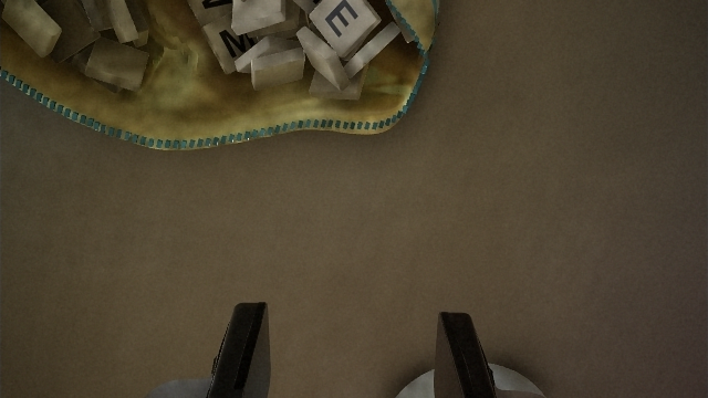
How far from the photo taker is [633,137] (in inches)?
10.73

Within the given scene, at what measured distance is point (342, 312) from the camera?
0.30 meters

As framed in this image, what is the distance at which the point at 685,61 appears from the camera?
0.26m

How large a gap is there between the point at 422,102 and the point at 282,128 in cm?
6.9

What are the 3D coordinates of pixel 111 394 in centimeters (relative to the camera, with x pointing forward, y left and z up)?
(31.3, 11.2, -9.0)

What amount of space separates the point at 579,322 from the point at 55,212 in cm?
23.0

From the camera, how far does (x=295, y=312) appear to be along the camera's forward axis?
0.30 meters

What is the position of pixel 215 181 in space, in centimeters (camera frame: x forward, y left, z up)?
(28.0, 5.7, 0.7)

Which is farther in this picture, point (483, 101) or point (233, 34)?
point (483, 101)

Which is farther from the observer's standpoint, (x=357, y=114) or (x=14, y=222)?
(x=14, y=222)

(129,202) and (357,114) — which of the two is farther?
(129,202)

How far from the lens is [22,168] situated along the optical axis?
0.913 ft

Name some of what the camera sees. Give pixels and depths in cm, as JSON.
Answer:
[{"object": "letter tile", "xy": [127, 27], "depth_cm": 22.8}]

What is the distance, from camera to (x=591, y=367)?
1.005 ft

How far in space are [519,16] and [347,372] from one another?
0.17 m

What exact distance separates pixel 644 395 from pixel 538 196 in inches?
4.39

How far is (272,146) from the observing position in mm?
275

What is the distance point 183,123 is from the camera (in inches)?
9.42
